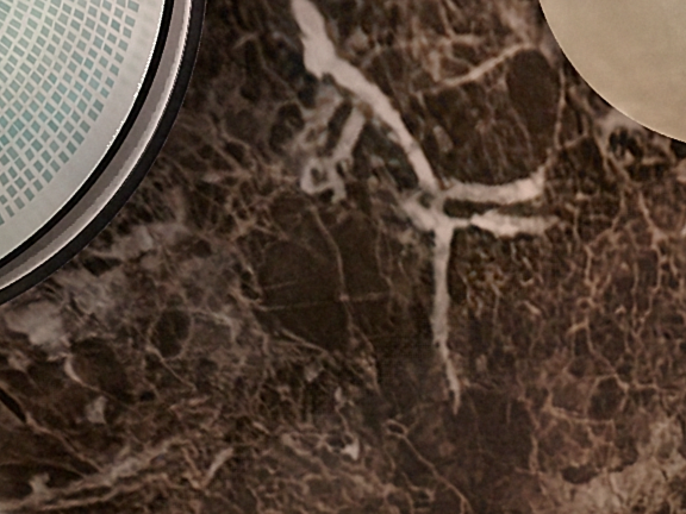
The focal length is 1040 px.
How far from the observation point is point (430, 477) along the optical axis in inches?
9.94

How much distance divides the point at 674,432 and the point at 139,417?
0.130m

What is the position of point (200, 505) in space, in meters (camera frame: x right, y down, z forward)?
(-0.034, 0.059, 0.245)

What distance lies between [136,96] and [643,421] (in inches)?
6.20

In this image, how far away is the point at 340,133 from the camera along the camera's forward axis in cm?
22.4

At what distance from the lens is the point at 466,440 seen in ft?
0.823

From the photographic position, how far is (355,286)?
0.770 feet

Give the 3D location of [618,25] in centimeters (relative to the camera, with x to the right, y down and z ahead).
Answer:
(4.9, -4.1, 18.6)

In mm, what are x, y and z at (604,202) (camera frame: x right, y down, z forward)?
(59, -12, 238)

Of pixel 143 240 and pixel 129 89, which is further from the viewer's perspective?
pixel 143 240

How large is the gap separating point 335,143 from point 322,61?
0.018m

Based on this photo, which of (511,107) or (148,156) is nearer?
(148,156)

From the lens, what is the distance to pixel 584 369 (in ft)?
0.820

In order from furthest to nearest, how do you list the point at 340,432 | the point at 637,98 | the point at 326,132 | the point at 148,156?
the point at 340,432 → the point at 326,132 → the point at 637,98 → the point at 148,156

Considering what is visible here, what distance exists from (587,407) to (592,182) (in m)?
0.056

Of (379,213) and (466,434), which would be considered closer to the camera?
(379,213)

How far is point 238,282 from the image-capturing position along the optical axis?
0.230m

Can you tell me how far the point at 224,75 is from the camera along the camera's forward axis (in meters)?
0.216

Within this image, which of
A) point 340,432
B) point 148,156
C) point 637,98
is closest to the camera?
point 148,156

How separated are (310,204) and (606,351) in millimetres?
81

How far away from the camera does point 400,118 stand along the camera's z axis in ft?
0.737

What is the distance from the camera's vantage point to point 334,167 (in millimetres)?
226

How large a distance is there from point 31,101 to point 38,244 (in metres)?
0.024
